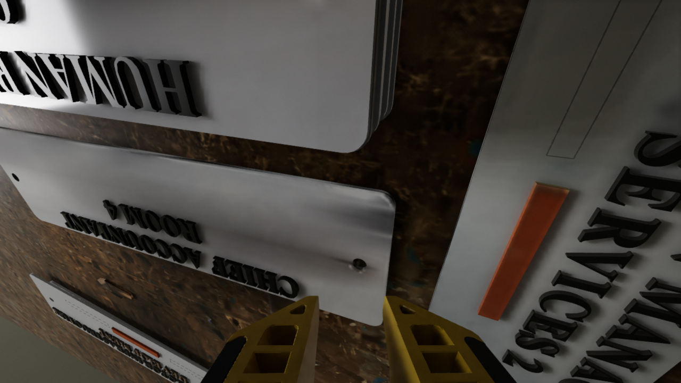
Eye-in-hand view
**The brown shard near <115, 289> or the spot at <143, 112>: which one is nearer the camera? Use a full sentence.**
Between the brown shard near <115, 289> and the spot at <143, 112>, the lens is nearest to the spot at <143, 112>.

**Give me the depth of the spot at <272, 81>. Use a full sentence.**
The distance between the camera and the spot at <272, 81> comes out to 104 mm.

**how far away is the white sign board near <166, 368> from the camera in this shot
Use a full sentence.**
From the viewpoint of this photo, the white sign board near <166, 368> is 440 mm away.

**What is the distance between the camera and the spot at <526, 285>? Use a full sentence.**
In camera coordinates, the spot at <526, 285> has a depth of 159 mm.

